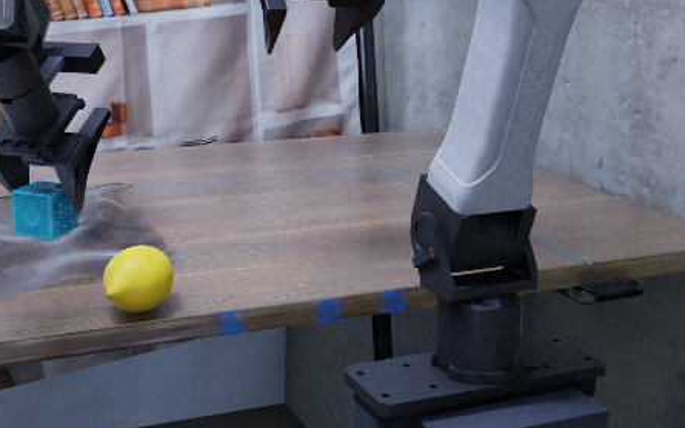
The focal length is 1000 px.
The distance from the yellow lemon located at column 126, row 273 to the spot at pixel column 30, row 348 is 0.106m.
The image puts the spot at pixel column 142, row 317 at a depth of 0.908m.
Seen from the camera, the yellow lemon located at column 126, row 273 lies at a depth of 0.888m.
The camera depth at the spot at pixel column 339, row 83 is 1.773m.
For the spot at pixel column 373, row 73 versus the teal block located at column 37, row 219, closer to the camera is the teal block located at column 37, row 219.
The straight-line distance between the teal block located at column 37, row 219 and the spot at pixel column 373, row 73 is 0.835m.
